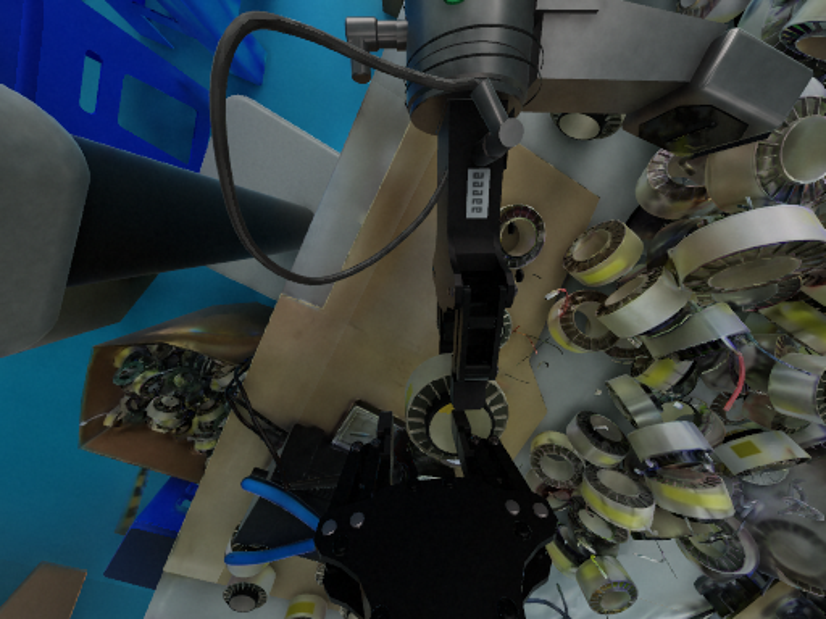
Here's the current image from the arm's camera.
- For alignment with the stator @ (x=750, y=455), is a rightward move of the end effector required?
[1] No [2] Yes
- 2
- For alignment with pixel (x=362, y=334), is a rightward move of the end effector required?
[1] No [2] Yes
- 1
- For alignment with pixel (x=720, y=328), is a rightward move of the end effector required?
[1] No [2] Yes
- 2
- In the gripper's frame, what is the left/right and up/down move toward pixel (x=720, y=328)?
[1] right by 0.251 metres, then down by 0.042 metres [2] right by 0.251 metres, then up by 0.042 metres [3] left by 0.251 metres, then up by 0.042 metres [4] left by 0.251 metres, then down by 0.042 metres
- 2
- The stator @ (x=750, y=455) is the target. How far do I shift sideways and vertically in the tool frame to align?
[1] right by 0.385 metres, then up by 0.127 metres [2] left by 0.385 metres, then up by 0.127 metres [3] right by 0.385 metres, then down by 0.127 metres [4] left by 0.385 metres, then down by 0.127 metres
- 3
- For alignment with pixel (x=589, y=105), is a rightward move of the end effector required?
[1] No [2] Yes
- 2
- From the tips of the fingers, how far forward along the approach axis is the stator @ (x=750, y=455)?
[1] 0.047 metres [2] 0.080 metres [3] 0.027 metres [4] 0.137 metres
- 2
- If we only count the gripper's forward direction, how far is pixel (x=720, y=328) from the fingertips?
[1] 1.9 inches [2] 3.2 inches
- 1
